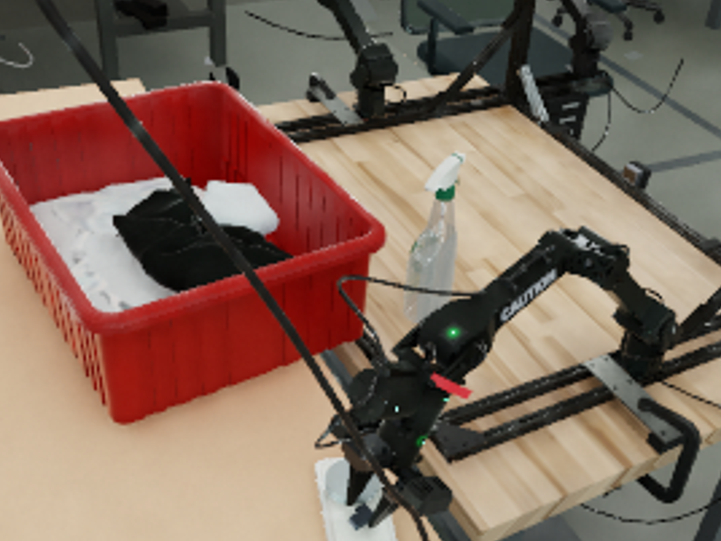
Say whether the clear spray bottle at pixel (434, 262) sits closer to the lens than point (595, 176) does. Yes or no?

Yes.

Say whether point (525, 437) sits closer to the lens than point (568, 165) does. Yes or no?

Yes.

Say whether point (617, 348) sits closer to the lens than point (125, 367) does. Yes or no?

No.

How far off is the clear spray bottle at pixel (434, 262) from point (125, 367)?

52 centimetres.

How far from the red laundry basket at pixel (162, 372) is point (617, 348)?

74 centimetres.

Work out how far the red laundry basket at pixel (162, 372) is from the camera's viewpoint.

129 centimetres.

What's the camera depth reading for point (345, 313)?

143 centimetres.

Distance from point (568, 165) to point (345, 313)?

83 centimetres.

